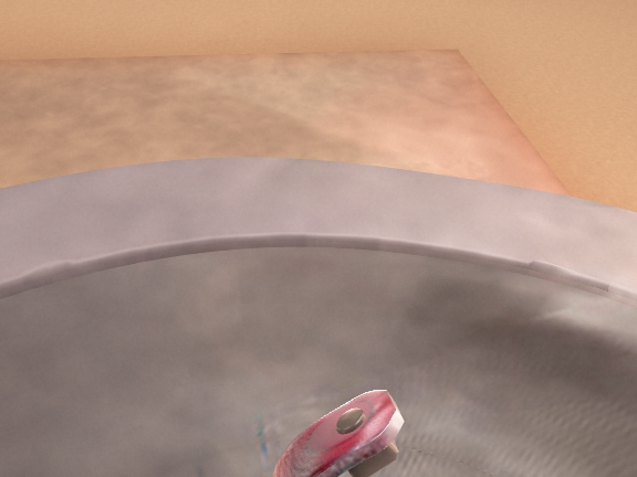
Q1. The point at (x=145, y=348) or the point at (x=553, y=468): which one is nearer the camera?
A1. It's the point at (x=145, y=348).

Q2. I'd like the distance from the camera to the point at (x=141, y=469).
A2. Its depth is about 138 mm.

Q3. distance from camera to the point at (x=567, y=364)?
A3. The point at (x=567, y=364) sits about 134 mm away.

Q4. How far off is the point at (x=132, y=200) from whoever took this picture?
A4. I'd say 118 mm.

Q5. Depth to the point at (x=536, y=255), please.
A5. It's 123 mm away.

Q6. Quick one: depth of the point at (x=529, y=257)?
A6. Estimated at 122 mm.

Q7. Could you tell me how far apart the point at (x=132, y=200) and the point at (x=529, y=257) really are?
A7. Roughly 100 mm.

